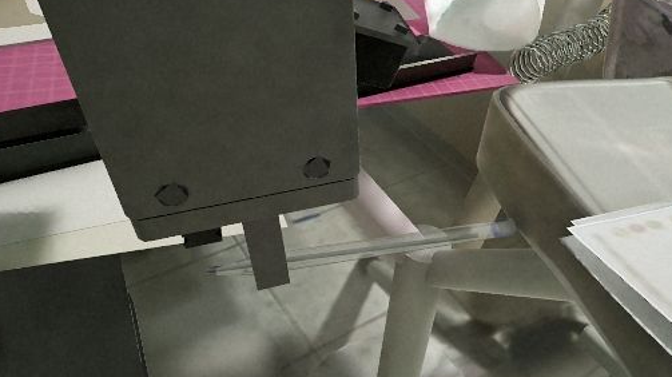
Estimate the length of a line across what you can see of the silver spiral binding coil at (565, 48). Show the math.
Real size: about 2.6 cm
Edges: (557, 31), (573, 64)
Size in pixels = sqrt((573 - 557)^2 + (64 - 31)^2) = 37 px
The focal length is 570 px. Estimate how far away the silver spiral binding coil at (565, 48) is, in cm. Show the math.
Distance from the camera = focal length * real size / size in pixels = 570 * 2.6 / 37 = 40.1 cm
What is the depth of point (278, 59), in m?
0.091
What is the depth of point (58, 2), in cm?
7.5
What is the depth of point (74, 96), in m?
0.302
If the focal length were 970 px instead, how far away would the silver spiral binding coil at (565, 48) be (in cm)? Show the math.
Distance from the camera = focal length * real size / size in pixels = 970 * 2.6 / 37 = 68.2 cm
